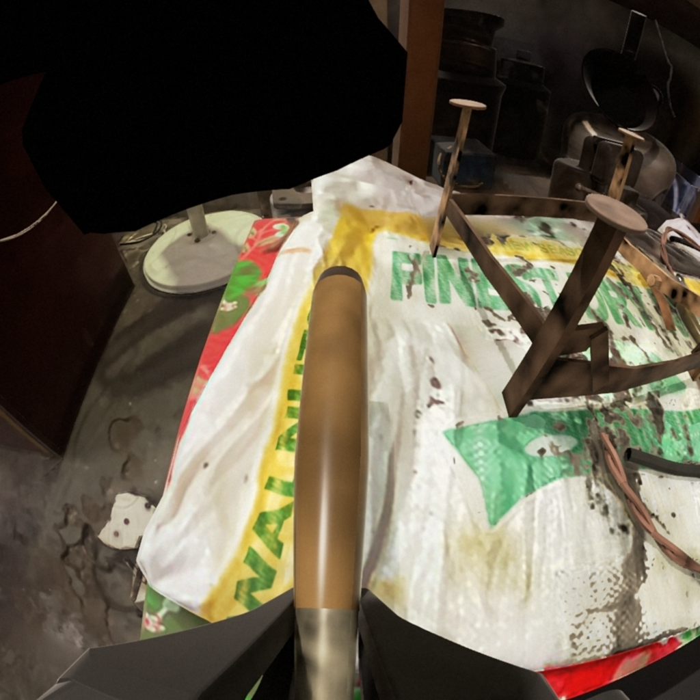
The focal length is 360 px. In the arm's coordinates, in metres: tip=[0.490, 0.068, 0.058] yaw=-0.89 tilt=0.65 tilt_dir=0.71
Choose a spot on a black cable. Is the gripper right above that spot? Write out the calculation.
Black cable: pixel (636, 456)
Where the gripper would land: (340, 606)
Gap right in the image ≈ 0.187 m
Gap up in the image ≈ 0.061 m
Image right, in the arm's axes = (cos(yaw), sin(yaw)) = (cos(-0.89), sin(-0.89)) = (0.629, -0.777)
Image up, in the arm's axes = (-sin(yaw), cos(yaw)) = (0.777, 0.629)
Move = gap right · image right + gap up · image up = 0.187 · (0.629, -0.777) + 0.061 · (0.777, 0.629) = (0.165, -0.107) m
Target = tip + move = (0.490, 0.068) + (0.165, -0.107) = (0.655, -0.039) m
Distance to move = √(0.165² + (-0.107)²) = 0.197 m
Lined up (within 0.02 m)? 0.197 ≥ 0.02, so no
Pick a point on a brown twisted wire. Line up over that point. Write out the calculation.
Brown twisted wire: pixel (670, 547)
Where the gripper would land: (340, 606)
Gap right in the image ≈ 0.195 m
Gap up in the image ≈ -0.004 m
Image right, in the arm's axes = (cos(yaw), sin(yaw)) = (cos(-0.89), sin(-0.89)) = (0.629, -0.777)
Image up, in the arm's axes = (-sin(yaw), cos(yaw)) = (0.777, 0.629)
Move = gap right · image right + gap up · image up = 0.195 · (0.629, -0.777) + (-0.004) · (0.777, 0.629) = (0.120, -0.154) m
Target = tip + move = (0.490, 0.068) + (0.120, -0.154) = (0.610, -0.086) m
Distance to move = √(0.120² + (-0.154)²) = 0.195 m
Lined up before the move (within 0.02 m)? 0.195 ≥ 0.02, so no
